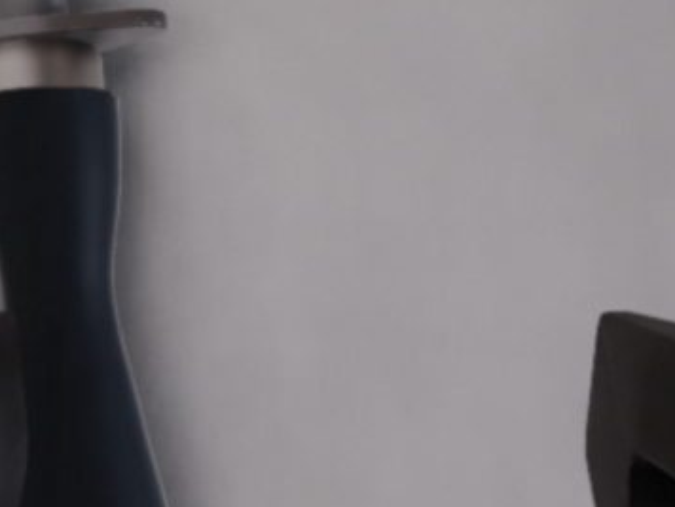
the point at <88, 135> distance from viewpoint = 18 centimetres
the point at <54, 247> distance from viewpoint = 18 centimetres
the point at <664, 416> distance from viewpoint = 9 centimetres
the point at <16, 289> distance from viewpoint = 18 centimetres
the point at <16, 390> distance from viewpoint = 11 centimetres
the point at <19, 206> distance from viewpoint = 18 centimetres
